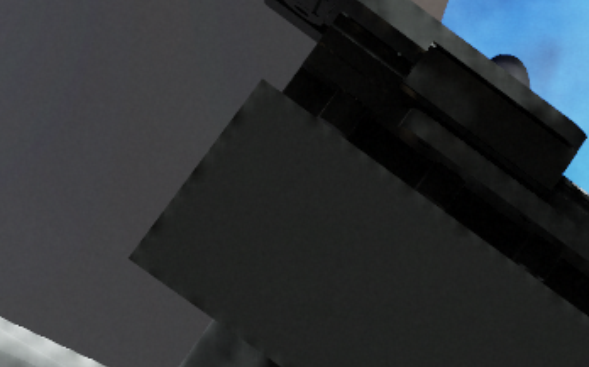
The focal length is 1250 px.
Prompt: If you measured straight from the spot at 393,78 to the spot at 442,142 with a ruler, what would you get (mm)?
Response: 14 millimetres

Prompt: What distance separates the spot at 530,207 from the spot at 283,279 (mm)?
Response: 63 millimetres

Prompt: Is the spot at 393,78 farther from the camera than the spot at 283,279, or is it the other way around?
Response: The spot at 393,78

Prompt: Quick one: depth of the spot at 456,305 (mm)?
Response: 144 millimetres

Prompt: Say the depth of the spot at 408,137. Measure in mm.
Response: 200 millimetres

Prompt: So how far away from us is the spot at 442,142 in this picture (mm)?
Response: 192 millimetres

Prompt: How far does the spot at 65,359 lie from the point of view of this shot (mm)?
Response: 193 millimetres

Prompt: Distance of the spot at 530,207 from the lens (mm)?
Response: 193 millimetres

